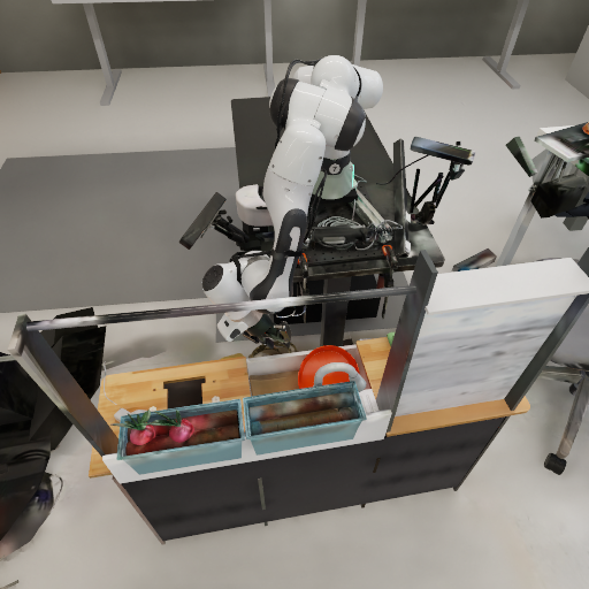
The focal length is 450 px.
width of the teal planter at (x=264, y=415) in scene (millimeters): 139
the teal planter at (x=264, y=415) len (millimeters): 265
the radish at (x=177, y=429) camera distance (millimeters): 962
